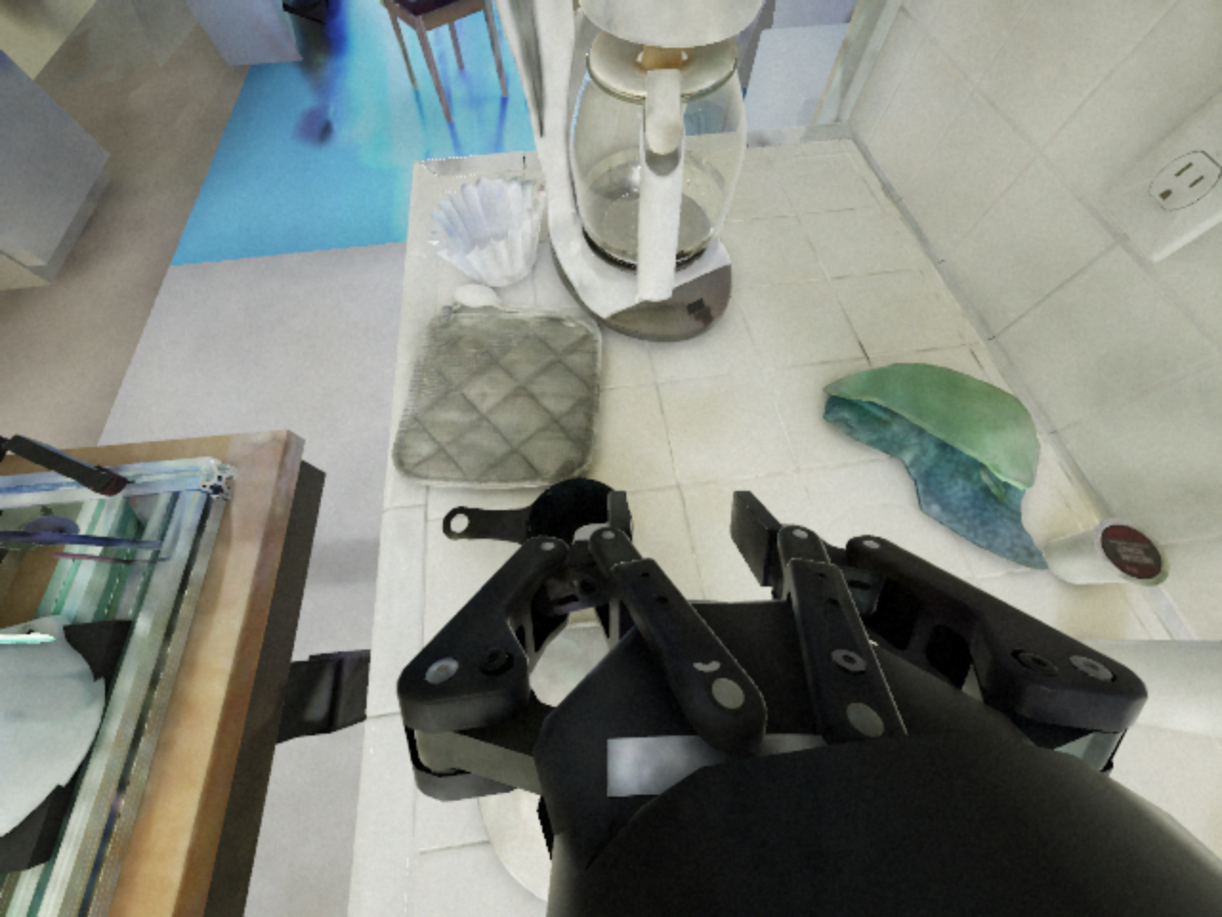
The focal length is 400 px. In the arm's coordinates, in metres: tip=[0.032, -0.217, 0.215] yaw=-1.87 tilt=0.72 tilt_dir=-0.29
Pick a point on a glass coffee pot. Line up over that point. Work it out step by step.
Glass coffee pot: pixel (688, 132)
Where the gripper would land: (645, 567)
Error right in the picture ≈ 0.028 m
Error up in the picture ≈ 0.279 m
Picture right, in the arm's axes = (cos(yaw), sin(yaw)) = (cos(-1.87), sin(-1.87)) = (-0.295, -0.956)
Picture up, in the arm's axes = (-sin(yaw), cos(yaw)) = (0.956, -0.295)
Move = error right × picture right + error up × picture up = 0.028 × (-0.295, -0.956) + 0.279 × (0.956, -0.295) = (0.258, -0.109) m
Target = tip + move = (0.032, -0.217) + (0.258, -0.109) = (0.290, -0.326) m
Length of the move = √(0.258² + (-0.109)²) = 0.280 m
Lined up before the move (within 0.02 m)? 0.280 ≥ 0.02, so no
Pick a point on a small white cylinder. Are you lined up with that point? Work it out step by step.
Small white cylinder: pixel (1140, 556)
Where the gripper would land: (645, 567)
Error right in the picture ≈ 0.354 m
Error up in the picture ≈ -0.001 m
Picture right, in the arm's axes = (cos(yaw), sin(yaw)) = (cos(-1.87), sin(-1.87)) = (-0.295, -0.956)
Picture up, in the arm's axes = (-sin(yaw), cos(yaw)) = (0.956, -0.295)
Move = error right × picture right + error up × picture up = 0.354 × (-0.295, -0.956) + (-0.001) × (0.956, -0.295) = (-0.105, -0.338) m
Target = tip + move = (0.032, -0.217) + (-0.105, -0.338) = (-0.073, -0.555) m
Length of the move = √((-0.105)² + (-0.338)²) = 0.354 m
Lined up (within 0.02 m)? 0.354 ≥ 0.02, so no
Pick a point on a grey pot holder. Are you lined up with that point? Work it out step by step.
Grey pot holder: pixel (491, 409)
Where the gripper would land: (645, 567)
Error right in the picture ≈ -0.143 m
Error up in the picture ≈ 0.147 m
Picture right, in the arm's axes = (cos(yaw), sin(yaw)) = (cos(-1.87), sin(-1.87)) = (-0.295, -0.956)
Picture up, in the arm's axes = (-sin(yaw), cos(yaw)) = (0.956, -0.295)
Move = error right × picture right + error up × picture up = -0.143 × (-0.295, -0.956) + 0.147 × (0.956, -0.295) = (0.183, 0.093) m
Target = tip + move = (0.032, -0.217) + (0.183, 0.093) = (0.215, -0.124) m
Length of the move = √(0.183² + 0.093²) = 0.205 m
Lined up (within 0.02 m)? 0.205 ≥ 0.02, so no
